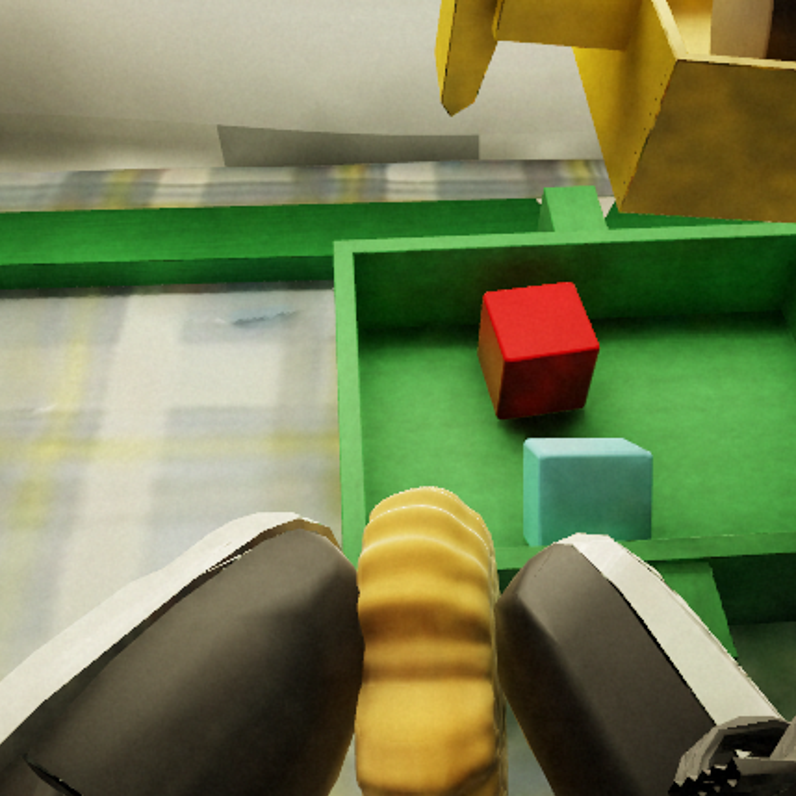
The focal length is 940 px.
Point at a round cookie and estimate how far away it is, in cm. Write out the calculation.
Position in the image: (440, 572)
Endpoints: (365, 643), (495, 643)
Apparent size = 495 - 365 = 130 px
Real size ~ 1.3 cm
Distance from the camera = focal length * real size / apparent size = 940 * 1.3 / 130 = 9.4 cm
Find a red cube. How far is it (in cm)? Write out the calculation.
Position in the image: (553, 370)
Endpoints: (530, 287), (546, 413)
Apparent size = sqrt((546 - 530)**2 + (413 - 287)**2) = 127 px
Real size ~ 3.8 cm
Distance from the camera = focal length * real size / apparent size = 940 * 3.8 / 127 = 28.1 cm
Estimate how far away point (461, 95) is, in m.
0.179
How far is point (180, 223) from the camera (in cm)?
33.4
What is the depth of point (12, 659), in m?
0.246
